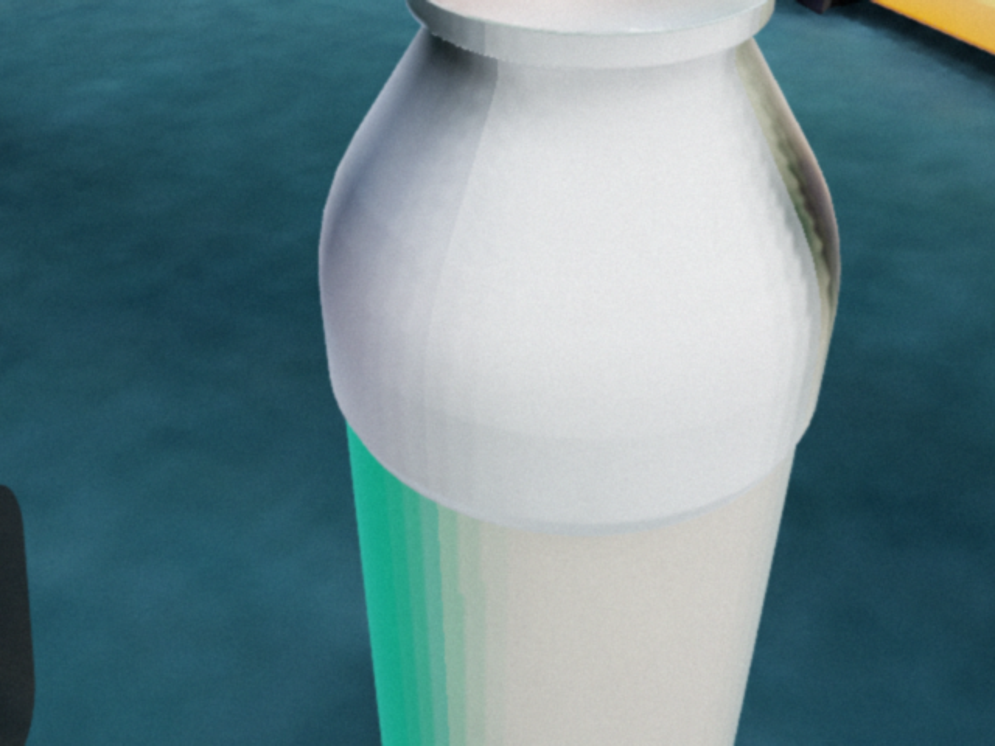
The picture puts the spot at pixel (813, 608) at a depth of 179 mm.
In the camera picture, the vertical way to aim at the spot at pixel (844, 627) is down.
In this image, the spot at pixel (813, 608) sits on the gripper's right.
